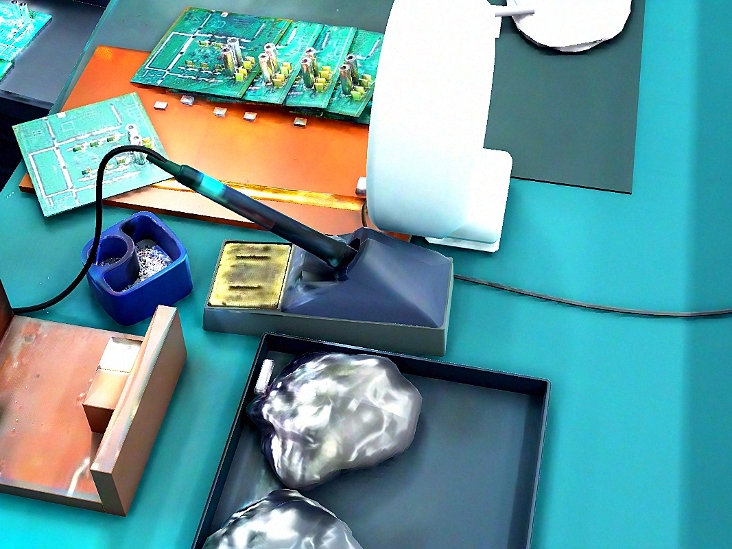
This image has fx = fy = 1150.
Given 20 inches, is the green circuit board near (x=192, y=44) nearer the camera than that? (Y/N) Answer: N.
If I'm looking through this camera, how far away is the white fan near (x=420, y=119)? Measure in inches. Answer: 32.9 inches.
Please tell me the depth of point (x=718, y=423) as seen from the camera. Measure in inches. Answer: 34.8 inches.
What is the depth value of point (x=162, y=390)? Measure in inches. Answer: 34.4 inches.
In three-dimensional space, how far apart are point (x=339, y=181) and the brown fixture near (x=25, y=372)? Measure in inches. Answer: 12.8 inches.
Which of point (x=546, y=96) and the black soldering iron near (x=322, y=241) is at the front, depth-wise? Answer: The black soldering iron near (x=322, y=241).
